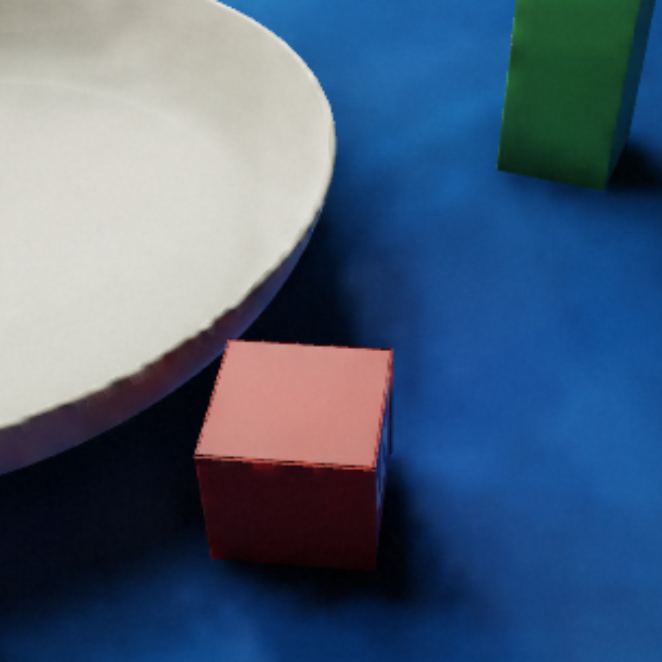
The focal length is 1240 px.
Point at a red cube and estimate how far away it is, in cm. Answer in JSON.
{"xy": [280, 433], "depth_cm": 20.8}
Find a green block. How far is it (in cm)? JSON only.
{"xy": [591, 104], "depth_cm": 29.4}
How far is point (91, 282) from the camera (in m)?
0.28
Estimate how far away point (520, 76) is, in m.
0.30
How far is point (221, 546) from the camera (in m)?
0.22
